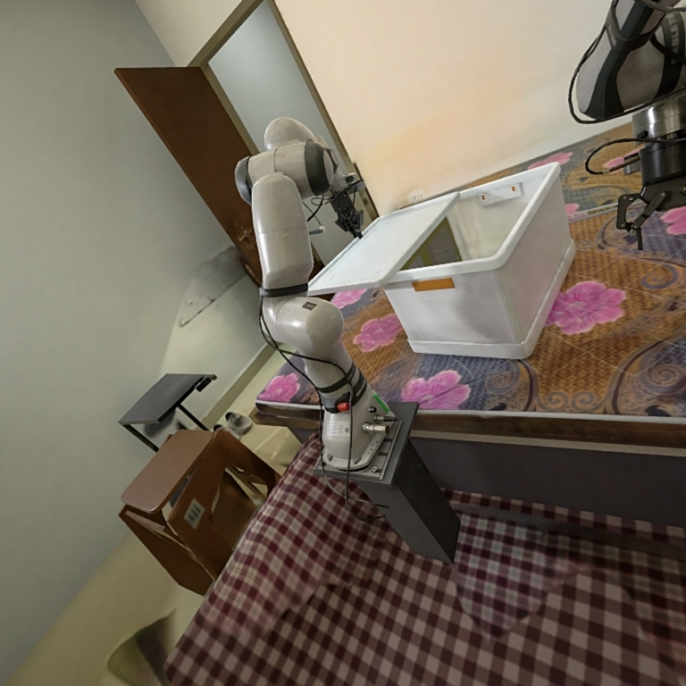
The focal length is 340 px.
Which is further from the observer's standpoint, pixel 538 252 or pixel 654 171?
pixel 538 252

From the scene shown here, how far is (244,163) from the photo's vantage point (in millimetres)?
736

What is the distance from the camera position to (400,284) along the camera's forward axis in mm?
935

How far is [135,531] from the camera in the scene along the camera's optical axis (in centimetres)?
127.2

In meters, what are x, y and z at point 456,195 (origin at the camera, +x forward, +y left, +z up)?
(1.106, -0.367, 0.476)

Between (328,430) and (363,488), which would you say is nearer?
(328,430)

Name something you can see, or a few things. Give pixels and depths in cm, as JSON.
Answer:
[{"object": "brown stool", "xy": [213, 538], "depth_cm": 118.2}, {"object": "white plastic lid", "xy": [394, 228], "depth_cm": 119.6}, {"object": "white storage box", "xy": [476, 322], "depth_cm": 86.9}]

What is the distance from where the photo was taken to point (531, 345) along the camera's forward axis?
855 mm

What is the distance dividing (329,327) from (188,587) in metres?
1.395

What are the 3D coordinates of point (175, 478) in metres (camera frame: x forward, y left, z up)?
(1.138, 0.555, -0.448)

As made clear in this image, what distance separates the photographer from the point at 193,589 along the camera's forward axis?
1410 mm

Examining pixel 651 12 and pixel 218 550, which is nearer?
pixel 651 12

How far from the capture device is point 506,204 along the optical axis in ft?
3.662

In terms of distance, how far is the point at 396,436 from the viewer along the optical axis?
2.763ft

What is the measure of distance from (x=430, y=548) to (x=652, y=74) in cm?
117.2

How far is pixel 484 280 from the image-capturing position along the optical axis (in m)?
0.772

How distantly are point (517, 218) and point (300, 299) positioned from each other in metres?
0.844

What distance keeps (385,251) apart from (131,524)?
133.2cm
